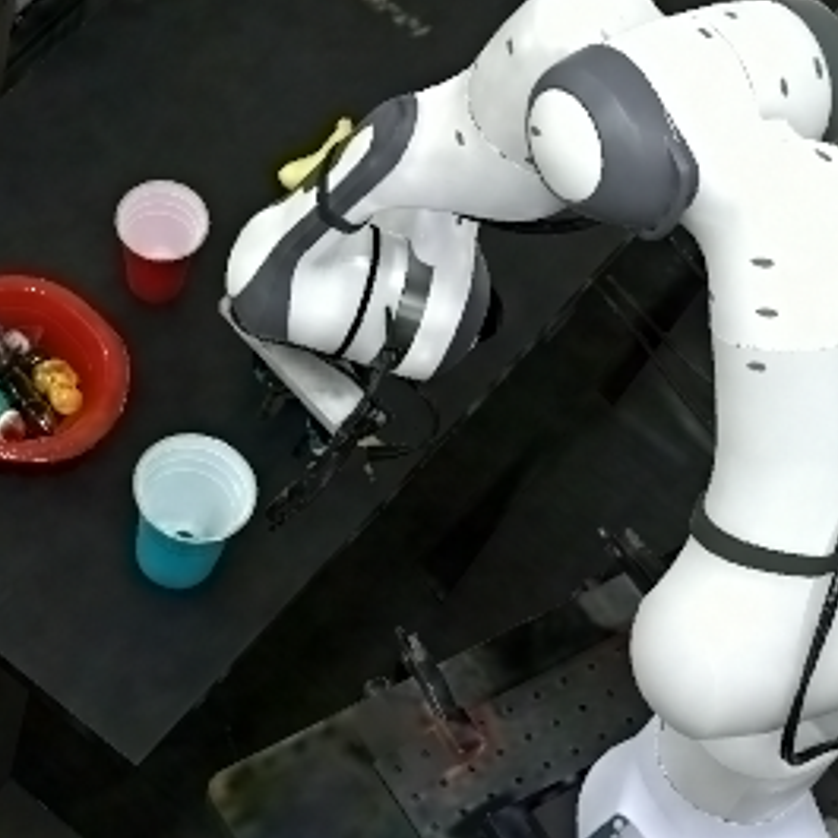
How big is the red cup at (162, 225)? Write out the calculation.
Actual size ≈ 10.8 cm
Edges: (162, 181), (162, 302)
Apparent size = 302 − 181 = 121 px
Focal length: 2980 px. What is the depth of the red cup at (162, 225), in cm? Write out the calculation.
Depth = focal length × actual size ÷ apparent size = 2980 × 10.8 ÷ 121 = 266.0 cm
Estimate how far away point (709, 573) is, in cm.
176.8
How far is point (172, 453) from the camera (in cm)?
236.8
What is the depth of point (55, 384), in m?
2.46
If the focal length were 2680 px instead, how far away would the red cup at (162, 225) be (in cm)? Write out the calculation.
Depth = focal length × actual size ÷ apparent size = 2680 × 10.8 ÷ 121 = 239.2 cm
